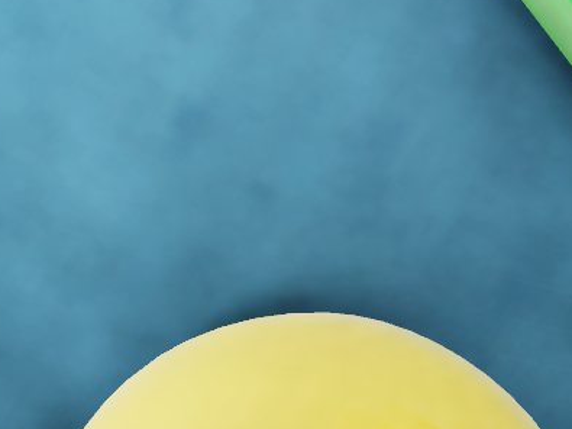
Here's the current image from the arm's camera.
Q: Estimate the camera's range to the surface at column 61, row 328.
A) 0.181 m
B) 0.091 m
C) 0.128 m
A: A
Q: Looking at this photo, what's the depth of the surface at column 3, row 319?
A) 0.104 m
B) 0.181 m
A: B
Q: How far away does the surface at column 362, row 148 sit from the point where this was shot?
A) 0.107 m
B) 0.174 m
A: B
Q: Distance of the surface at column 513, row 326 from camera < 0.3 m?
A) Yes
B) No
A: A
